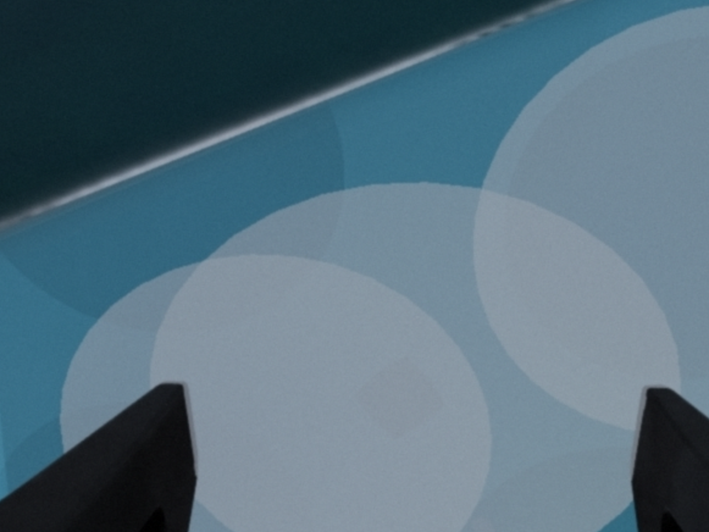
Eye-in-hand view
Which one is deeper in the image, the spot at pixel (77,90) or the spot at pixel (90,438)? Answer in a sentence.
The spot at pixel (90,438) is farther.
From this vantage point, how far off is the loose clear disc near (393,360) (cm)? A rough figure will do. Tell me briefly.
11 cm.
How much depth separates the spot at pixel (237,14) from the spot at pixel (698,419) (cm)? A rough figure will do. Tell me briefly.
By about 7 cm.
